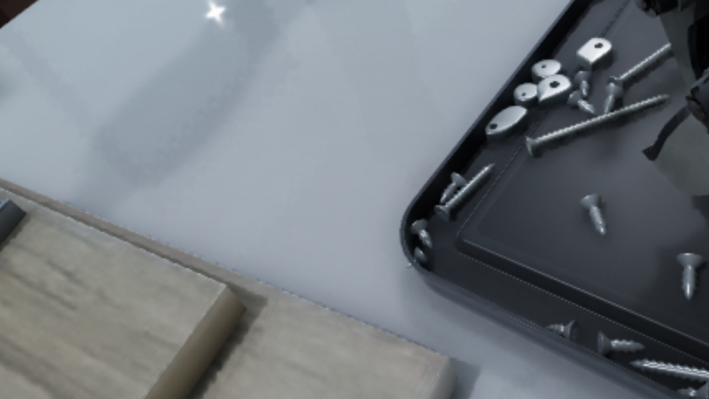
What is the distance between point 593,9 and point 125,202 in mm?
209

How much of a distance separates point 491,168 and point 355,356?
3.06 inches

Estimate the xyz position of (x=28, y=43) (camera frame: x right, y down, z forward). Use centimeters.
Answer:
(-21.4, -10.3, 39.9)

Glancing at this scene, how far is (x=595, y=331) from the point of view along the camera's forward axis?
0.490 feet

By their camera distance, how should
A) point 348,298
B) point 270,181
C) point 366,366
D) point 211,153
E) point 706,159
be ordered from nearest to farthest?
point 706,159 → point 366,366 → point 348,298 → point 270,181 → point 211,153

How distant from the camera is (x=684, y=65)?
137 mm

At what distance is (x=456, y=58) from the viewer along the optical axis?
24.4 centimetres

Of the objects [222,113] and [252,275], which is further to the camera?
[222,113]

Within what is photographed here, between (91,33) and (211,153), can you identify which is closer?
(211,153)

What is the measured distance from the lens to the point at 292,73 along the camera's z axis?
0.277m

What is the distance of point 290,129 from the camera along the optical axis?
0.250m

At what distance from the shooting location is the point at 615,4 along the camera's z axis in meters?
0.227

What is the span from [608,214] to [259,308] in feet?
0.345

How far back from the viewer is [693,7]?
0.118 metres

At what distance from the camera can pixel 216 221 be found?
0.230 meters

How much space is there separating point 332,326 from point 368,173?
0.072 meters

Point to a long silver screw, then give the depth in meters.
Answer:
(560, 133), 0.185 meters

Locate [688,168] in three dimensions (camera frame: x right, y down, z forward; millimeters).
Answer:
(67, -6, 115)

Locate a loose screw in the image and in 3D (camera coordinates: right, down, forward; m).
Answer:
(446, 217), at (0.029, 0.006, 0.186)
